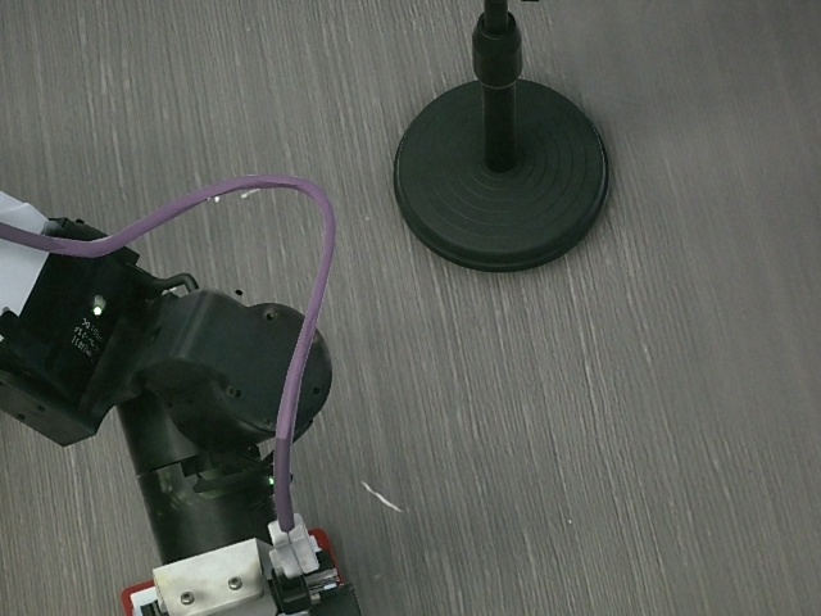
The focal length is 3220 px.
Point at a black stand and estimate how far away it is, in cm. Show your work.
Pixel: (506, 139)
Endpoints: (430, 102), (604, 207)
Size in pixels = √((604 - 430)² + (207 - 102)²) = 203 px
Real size ≈ 10.6 cm
Depth = focal length · real size / size in pixels = 3220 · 10.6 / 203 = 168.1 cm
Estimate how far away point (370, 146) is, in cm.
168.4
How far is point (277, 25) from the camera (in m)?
1.72
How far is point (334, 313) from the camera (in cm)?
164.1
